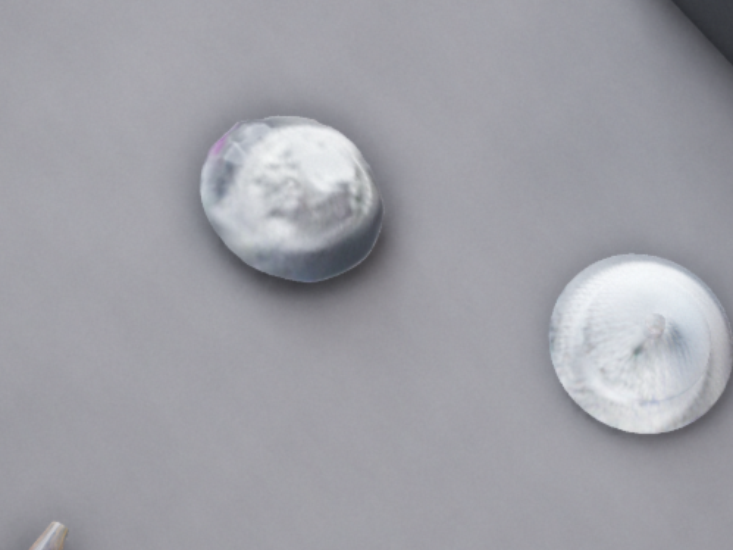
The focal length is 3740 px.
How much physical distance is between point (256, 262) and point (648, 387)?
0.07 m

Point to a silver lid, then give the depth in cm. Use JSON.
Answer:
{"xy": [663, 369], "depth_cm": 59.4}

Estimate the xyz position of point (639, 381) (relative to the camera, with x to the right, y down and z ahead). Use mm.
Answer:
(43, 17, 594)

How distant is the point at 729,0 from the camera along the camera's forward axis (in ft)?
1.99

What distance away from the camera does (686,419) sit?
0.60m

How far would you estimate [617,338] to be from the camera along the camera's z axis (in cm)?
59.4

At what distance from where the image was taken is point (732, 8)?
60.7 cm

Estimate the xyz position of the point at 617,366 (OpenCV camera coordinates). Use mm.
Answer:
(40, 15, 594)

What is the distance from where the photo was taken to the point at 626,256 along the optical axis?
0.60 meters

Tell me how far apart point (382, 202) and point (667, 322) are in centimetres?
4.9

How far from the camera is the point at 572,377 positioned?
1.955ft

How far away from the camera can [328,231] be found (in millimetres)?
591

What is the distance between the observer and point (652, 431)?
59.6 cm
